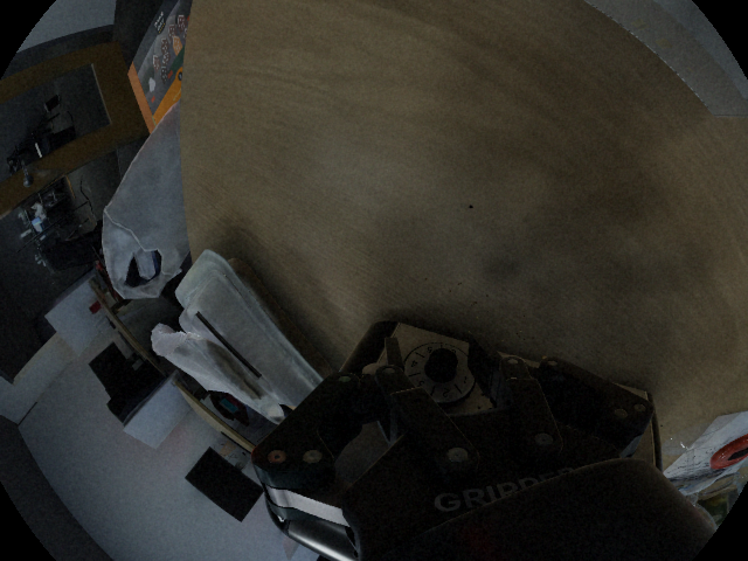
> How far do the arm's fingertips sit from the white food container at (271, 357)?
A) 7 inches
B) 12 inches
C) 5 inches
A
> In this image, how far are the gripper's fingertips from the white tray at (274, 313)?
A) 8 inches
B) 17 inches
A
> The white wrapping at (179, 351) on the left side of the tool?
A) No
B) Yes
B
